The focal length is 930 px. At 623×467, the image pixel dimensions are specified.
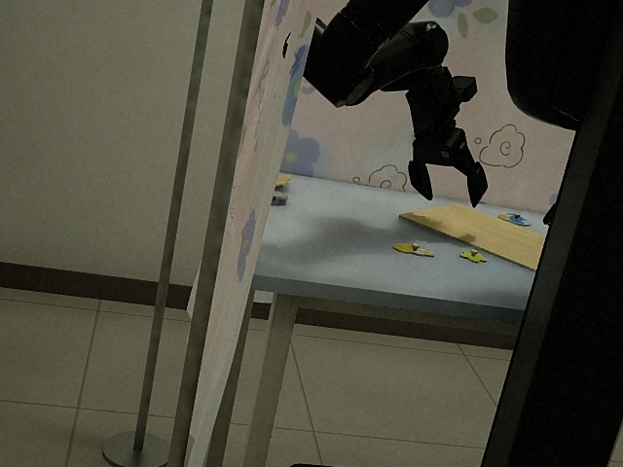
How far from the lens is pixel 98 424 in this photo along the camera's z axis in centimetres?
225.9

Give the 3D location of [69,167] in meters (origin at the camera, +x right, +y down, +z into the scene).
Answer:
(-0.728, -0.198, 2.818)

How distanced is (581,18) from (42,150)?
1955 mm

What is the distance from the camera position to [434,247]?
162.0 centimetres

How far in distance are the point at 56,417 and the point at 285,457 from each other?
1.841ft

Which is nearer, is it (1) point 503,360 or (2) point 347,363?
(2) point 347,363

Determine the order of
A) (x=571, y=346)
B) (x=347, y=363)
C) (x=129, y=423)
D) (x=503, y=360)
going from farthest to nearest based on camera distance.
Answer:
(x=503, y=360)
(x=347, y=363)
(x=129, y=423)
(x=571, y=346)

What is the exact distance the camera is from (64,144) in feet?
9.165

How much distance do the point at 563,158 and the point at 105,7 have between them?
4.660 feet

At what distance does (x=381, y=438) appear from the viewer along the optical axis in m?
2.457

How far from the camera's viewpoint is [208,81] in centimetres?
278.8

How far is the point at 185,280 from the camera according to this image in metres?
2.984

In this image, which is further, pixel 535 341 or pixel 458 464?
pixel 458 464

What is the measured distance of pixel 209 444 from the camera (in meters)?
1.999

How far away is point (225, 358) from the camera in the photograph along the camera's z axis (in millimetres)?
1305

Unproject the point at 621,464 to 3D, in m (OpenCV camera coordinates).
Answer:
(0.865, 0.645, 2.574)

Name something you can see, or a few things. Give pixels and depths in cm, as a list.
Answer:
- cream wooden board (472, 222): 180.7 cm

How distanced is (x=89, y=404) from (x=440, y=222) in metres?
1.087
